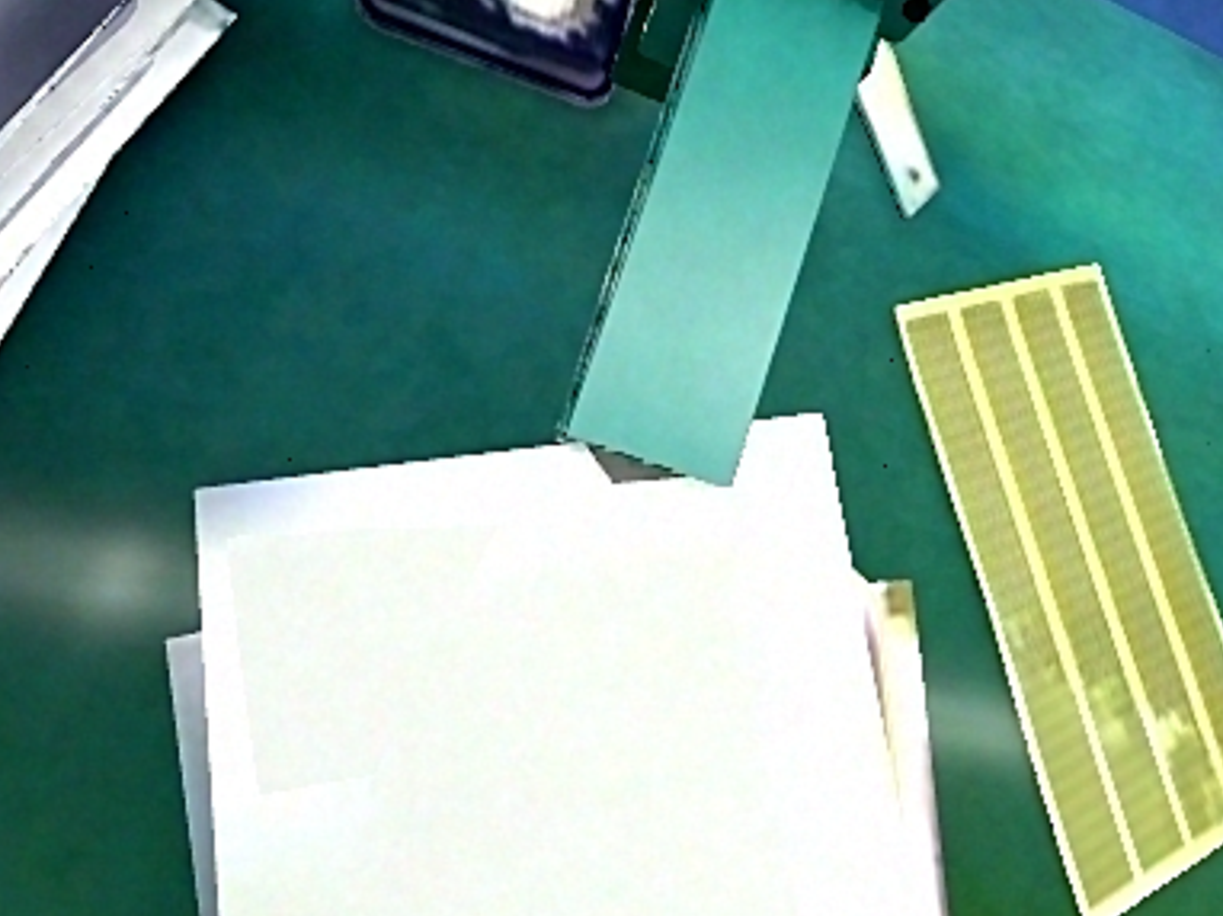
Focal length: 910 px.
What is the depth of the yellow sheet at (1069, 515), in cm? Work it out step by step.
Physical span ≈ 20.1 cm
Endpoints: (993, 285), (1187, 867)
Span in pixels = √((1187 - 993)² + (867 - 285)²) = 613 px
Distance = focal length × physical span / span in pixels = 910 × 20.1 / 613 = 29.8 cm
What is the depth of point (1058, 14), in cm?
36.6
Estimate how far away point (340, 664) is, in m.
0.12
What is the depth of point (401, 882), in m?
0.11
